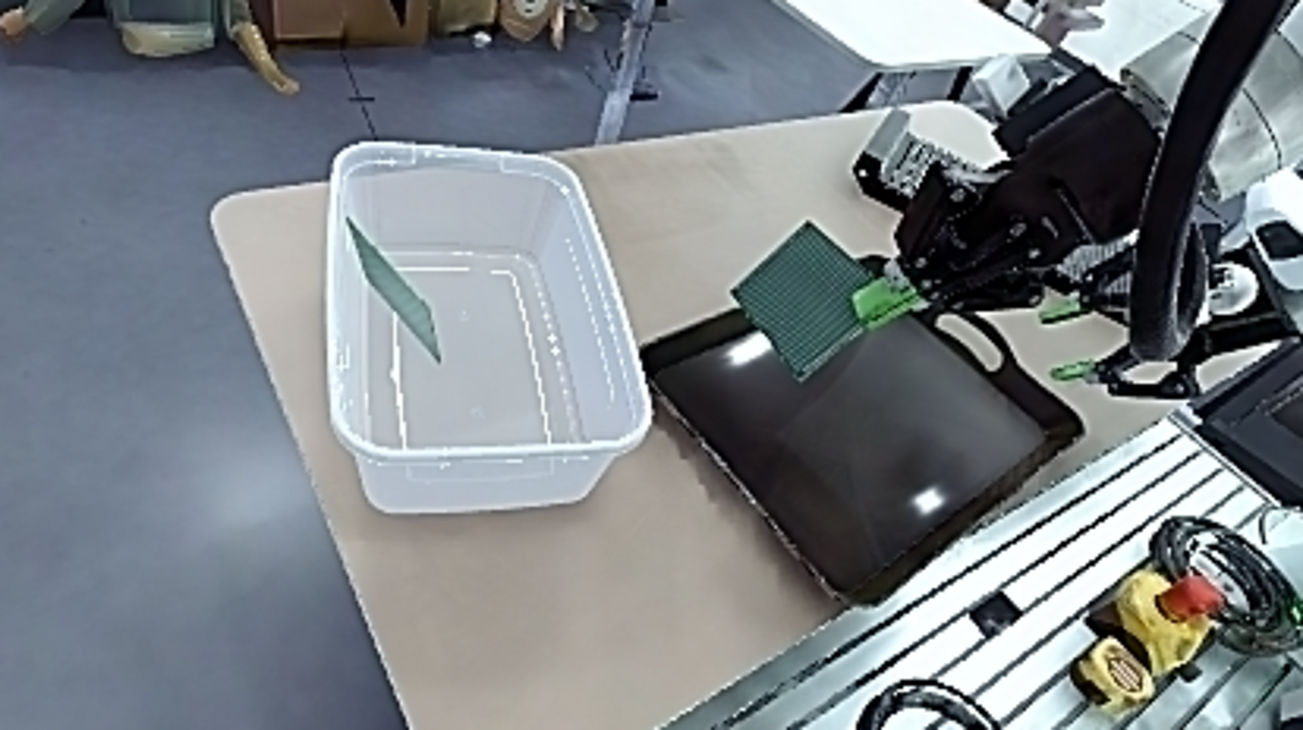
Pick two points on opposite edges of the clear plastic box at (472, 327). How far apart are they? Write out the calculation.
Actual size ≈ 22.1 cm
Endpoints: (327, 327), (628, 327)
Size in pixels = 628 - 327 = 301 px
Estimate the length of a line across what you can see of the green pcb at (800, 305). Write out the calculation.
Actual size ≈ 7.9 cm
Endpoints: (765, 336), (852, 260)
Size in pixels = sqrt((852 - 765)^2 + (336 - 260)^2) = 116 px
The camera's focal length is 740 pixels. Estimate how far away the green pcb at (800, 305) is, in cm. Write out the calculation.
Depth = focal length * actual size / size in pixels = 740 * 7.9 / 116 = 50.4 cm
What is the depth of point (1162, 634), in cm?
71.1
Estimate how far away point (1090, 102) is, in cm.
40.2
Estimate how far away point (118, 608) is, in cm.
128.0
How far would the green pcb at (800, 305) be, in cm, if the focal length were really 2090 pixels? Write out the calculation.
Depth = focal length * actual size / size in pixels = 2090 * 7.9 / 116 = 142.3 cm
